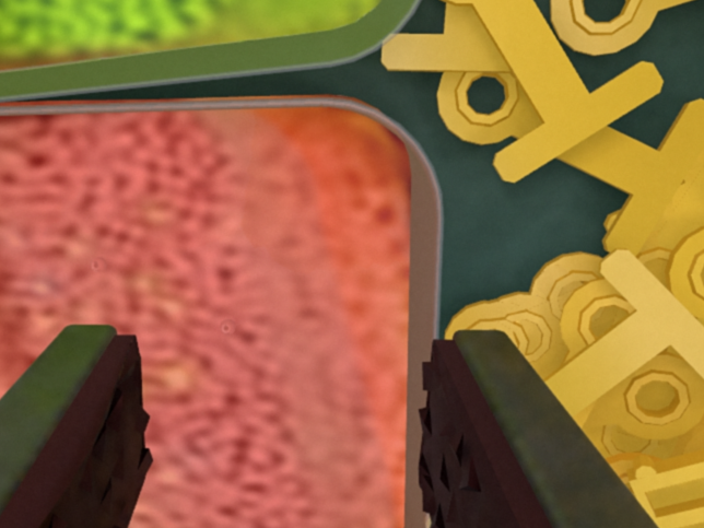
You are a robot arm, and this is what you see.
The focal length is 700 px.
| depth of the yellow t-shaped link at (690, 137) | 151 mm |
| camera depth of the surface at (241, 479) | 160 mm |
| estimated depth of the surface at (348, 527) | 157 mm |
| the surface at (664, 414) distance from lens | 159 mm |
